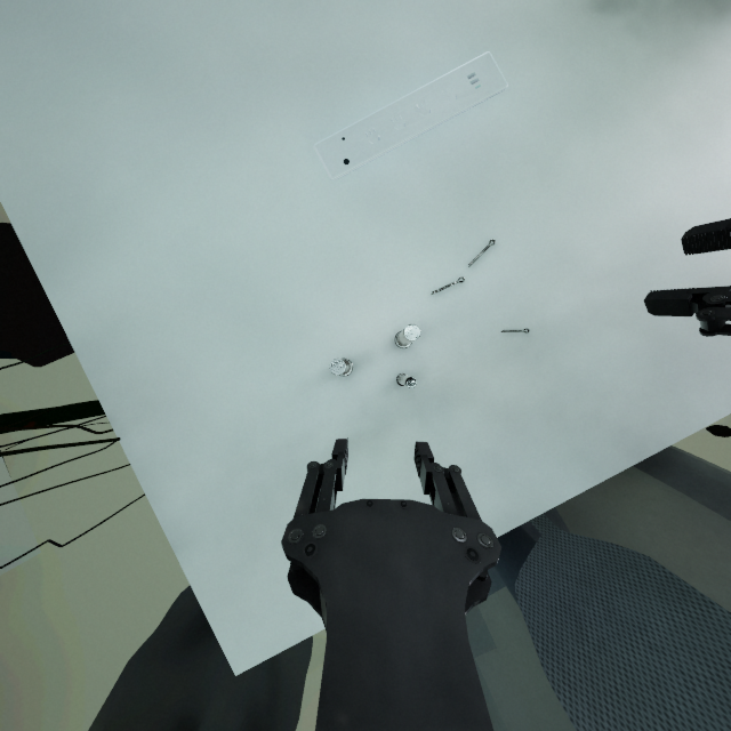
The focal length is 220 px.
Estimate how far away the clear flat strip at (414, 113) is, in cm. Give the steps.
Physical size ≈ 29.3 cm
Endpoints: (321, 164), (500, 68)
Size in the image = √((500 − 321)² + (164 − 68)²) = 203 px
Distance from the camera = focal length × physical size ÷ size in the image = 220 × 29.3 ÷ 203 = 31.8 cm
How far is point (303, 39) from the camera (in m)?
0.325
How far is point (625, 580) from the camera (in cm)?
26.1
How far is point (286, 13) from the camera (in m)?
0.325
